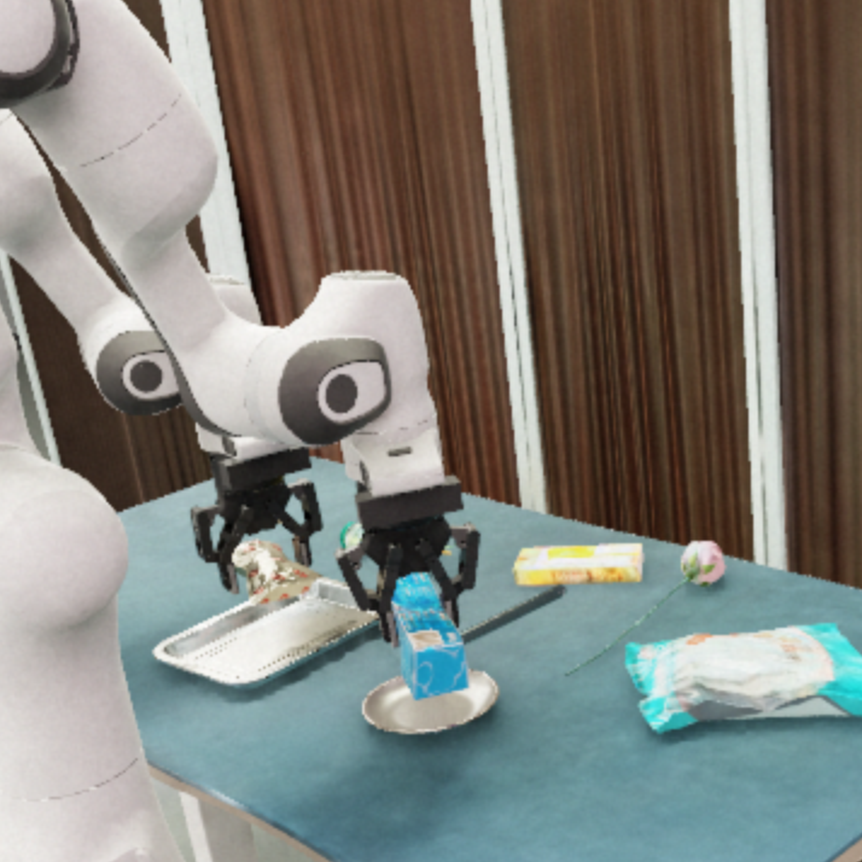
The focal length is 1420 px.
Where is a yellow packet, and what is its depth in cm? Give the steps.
Location: (534, 573)
Edge pixels: (514, 568), (642, 562)
Apparent span = √((642 − 514)² + (568 − 562)²) = 128 px
True span ≈ 15.0 cm
Depth = focal length × true span ÷ apparent span = 1420 × 15.0 ÷ 128 = 166.4 cm
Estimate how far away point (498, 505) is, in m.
1.93
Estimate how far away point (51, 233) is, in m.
1.43
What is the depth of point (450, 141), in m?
1.95
